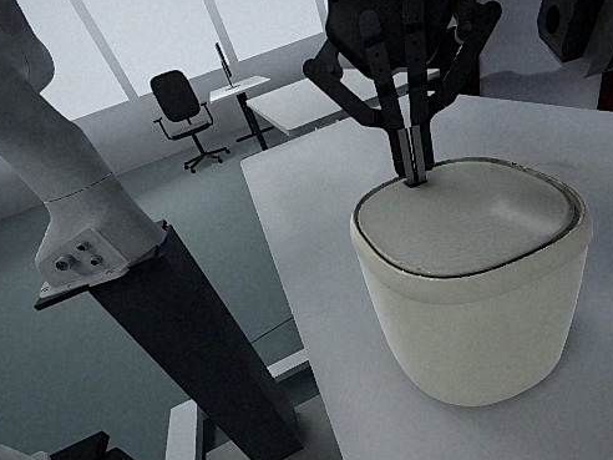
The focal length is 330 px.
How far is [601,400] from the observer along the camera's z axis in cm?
19.0

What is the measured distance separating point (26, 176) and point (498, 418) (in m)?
0.67

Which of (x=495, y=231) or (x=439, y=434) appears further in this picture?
(x=439, y=434)

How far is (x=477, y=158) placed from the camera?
0.24 metres

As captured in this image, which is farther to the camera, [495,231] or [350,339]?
[350,339]

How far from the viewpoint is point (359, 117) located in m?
0.23

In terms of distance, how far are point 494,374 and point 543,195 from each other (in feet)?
0.36

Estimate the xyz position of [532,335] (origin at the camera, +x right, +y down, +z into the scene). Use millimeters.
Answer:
(127, 60, 170)

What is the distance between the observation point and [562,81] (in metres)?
0.84

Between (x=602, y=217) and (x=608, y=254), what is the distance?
6.4 cm

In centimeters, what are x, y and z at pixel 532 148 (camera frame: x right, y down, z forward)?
(35.7, -12.6, 49.4)

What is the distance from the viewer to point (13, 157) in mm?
528

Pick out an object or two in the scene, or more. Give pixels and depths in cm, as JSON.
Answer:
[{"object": "cream trash bin", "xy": [491, 314], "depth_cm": 15.6}]

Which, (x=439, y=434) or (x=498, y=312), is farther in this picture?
(x=439, y=434)

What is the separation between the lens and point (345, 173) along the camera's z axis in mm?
657

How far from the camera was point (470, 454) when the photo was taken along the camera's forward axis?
0.19m

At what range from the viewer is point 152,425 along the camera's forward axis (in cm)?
131.0

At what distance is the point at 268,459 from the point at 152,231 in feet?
2.47
